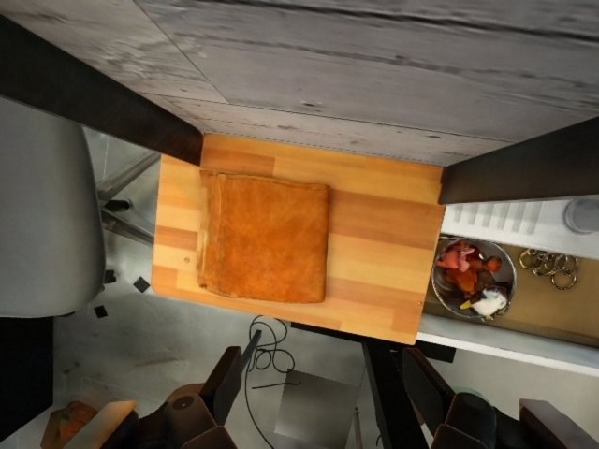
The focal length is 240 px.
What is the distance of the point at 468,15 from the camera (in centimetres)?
8.1

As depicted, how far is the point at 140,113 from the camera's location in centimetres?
23.5

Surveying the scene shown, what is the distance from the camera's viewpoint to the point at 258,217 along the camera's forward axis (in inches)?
13.17

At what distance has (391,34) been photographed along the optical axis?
0.10m

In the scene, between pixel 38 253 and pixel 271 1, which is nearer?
pixel 271 1

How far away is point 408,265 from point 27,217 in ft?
2.19

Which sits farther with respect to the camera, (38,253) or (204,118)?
(38,253)

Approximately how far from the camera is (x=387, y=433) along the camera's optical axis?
48.8cm

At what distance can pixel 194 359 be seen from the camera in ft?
3.42

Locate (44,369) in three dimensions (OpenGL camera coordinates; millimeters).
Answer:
(-1114, -639, -1107)

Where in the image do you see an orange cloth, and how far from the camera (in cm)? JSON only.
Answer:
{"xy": [241, 232], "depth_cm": 34.0}

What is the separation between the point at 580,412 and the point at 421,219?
4.052ft

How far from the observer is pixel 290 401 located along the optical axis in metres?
1.00

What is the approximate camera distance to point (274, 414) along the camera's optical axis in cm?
101.3

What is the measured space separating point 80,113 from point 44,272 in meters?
0.46

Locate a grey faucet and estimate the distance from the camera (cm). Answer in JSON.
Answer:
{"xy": [575, 218], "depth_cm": 27.7}

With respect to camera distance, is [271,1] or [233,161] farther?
[233,161]

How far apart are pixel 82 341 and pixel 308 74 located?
1494 mm

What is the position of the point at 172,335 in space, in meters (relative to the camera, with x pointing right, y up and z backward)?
(-0.531, -0.470, -1.044)
